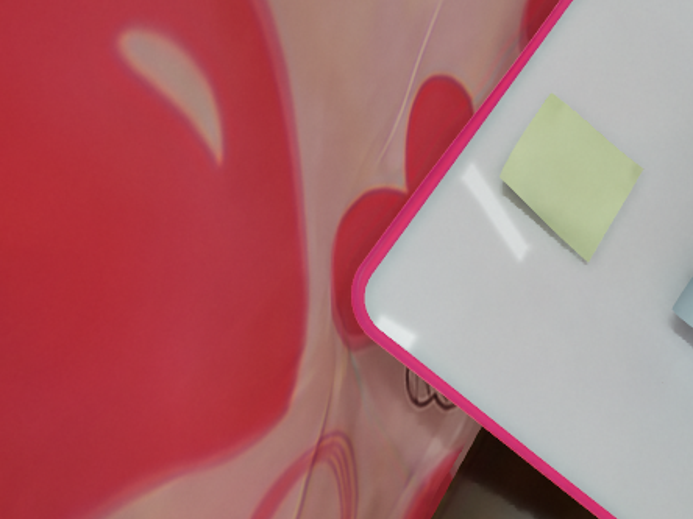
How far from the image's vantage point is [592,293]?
14.12 inches

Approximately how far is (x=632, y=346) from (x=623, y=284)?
3.7 centimetres

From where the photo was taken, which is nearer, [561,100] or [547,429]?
[547,429]

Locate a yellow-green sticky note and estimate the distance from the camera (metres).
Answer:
(590,184), 0.366 metres

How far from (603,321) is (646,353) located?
1.29 inches

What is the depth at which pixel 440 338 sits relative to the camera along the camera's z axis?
0.333 metres

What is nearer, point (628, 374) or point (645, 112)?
point (628, 374)

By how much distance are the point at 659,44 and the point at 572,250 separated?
0.523ft

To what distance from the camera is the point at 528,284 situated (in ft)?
1.147

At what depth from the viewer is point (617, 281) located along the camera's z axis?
364 mm

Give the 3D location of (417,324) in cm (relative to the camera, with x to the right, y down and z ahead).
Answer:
(3.9, 3.5, 33.1)

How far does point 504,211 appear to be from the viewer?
13.86 inches

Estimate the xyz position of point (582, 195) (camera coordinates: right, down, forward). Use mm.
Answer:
(143, -39, 364)

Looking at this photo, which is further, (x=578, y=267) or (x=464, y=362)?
(x=578, y=267)

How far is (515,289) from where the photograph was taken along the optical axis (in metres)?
0.347

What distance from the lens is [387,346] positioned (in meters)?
0.323

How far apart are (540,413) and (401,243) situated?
0.398ft

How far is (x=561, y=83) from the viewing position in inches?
14.66
